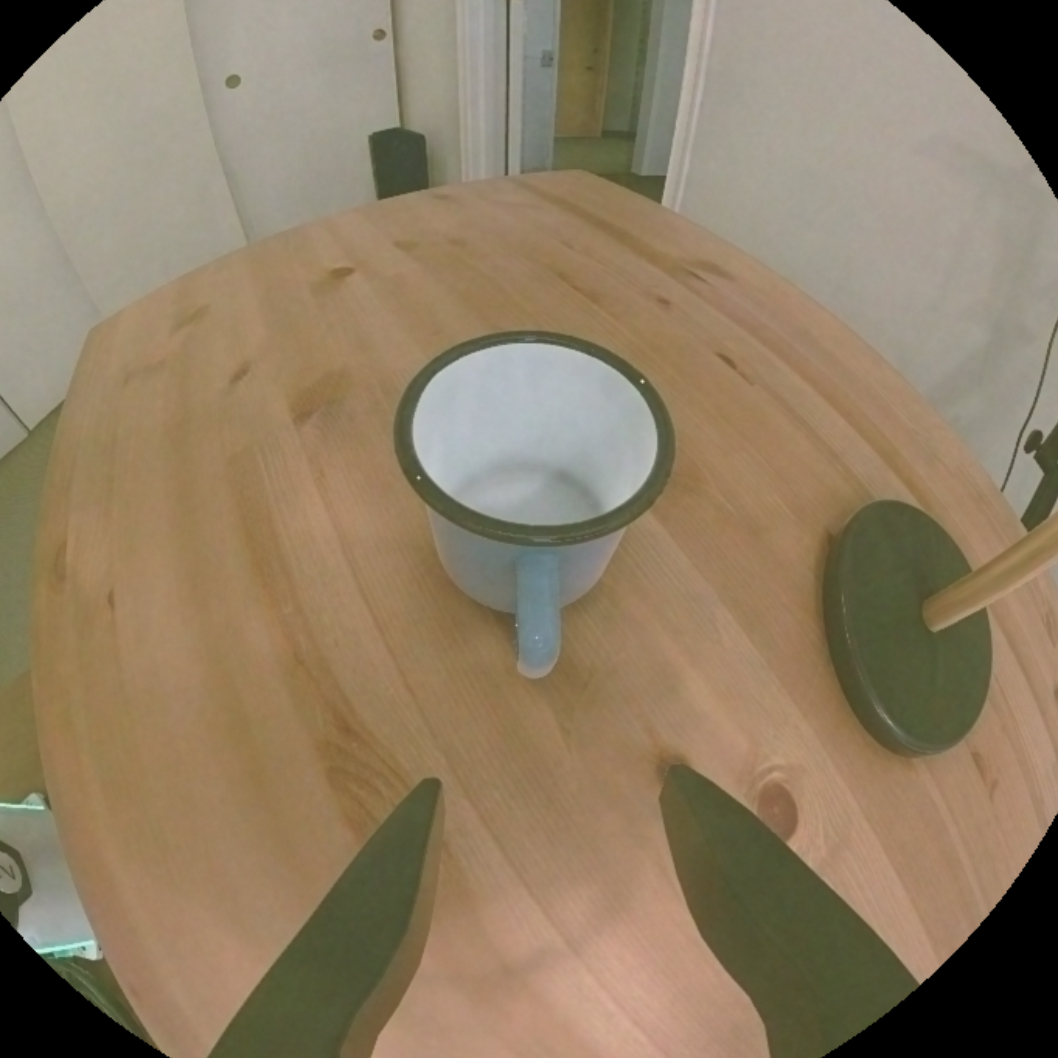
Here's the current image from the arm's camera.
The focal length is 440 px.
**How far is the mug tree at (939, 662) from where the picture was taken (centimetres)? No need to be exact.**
approximately 14cm

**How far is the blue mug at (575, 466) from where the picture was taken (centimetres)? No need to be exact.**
approximately 21cm

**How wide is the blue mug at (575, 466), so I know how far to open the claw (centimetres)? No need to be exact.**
approximately 8cm

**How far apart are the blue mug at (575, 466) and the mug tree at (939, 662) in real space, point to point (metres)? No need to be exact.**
approximately 0.23m

